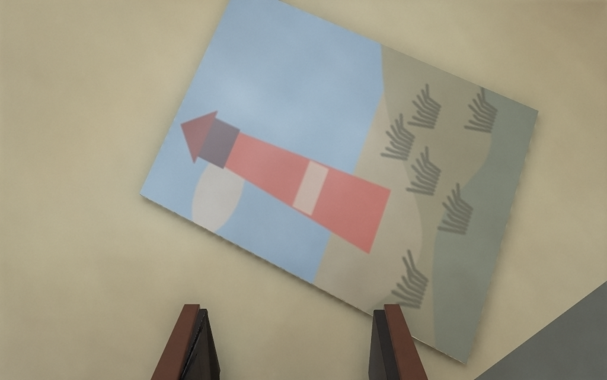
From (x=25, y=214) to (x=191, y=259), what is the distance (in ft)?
0.215

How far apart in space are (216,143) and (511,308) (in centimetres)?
12.4

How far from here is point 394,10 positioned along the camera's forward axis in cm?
20.8

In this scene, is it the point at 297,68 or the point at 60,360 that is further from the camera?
the point at 297,68

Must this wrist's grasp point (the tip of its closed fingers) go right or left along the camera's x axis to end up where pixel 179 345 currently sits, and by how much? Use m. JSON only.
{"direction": "left", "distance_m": 0.028}

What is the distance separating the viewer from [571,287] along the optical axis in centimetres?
17.2

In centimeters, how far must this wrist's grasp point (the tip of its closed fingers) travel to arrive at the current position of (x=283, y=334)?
2.8

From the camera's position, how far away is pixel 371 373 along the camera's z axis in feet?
0.453

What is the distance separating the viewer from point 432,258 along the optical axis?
172mm

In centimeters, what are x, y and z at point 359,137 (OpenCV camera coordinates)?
(2.2, -2.0, 18.6)

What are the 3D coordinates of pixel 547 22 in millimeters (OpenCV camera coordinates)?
(105, -72, 206)

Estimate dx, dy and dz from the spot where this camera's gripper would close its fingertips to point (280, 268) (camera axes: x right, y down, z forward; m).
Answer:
(-0.005, -0.016, 0.034)

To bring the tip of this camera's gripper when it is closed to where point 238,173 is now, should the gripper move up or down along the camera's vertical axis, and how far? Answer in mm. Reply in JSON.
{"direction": "up", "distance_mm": 50}

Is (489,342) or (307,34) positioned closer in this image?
(489,342)

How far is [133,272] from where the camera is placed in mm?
173

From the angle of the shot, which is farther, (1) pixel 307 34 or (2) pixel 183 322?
(1) pixel 307 34

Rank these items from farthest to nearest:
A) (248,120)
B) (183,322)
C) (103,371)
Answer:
(248,120) → (103,371) → (183,322)

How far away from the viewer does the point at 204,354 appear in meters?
0.130

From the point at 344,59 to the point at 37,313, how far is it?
5.87 inches

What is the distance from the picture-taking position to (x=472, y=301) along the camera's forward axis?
0.167 meters

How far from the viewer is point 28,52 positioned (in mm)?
201

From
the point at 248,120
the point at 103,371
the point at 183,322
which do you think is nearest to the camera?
the point at 183,322

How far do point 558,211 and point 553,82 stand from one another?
0.180 ft

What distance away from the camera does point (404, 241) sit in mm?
174

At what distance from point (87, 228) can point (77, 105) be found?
0.171ft

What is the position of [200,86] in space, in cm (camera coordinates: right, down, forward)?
(-4.2, -4.1, 19.3)

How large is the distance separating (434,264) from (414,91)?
6.9 cm
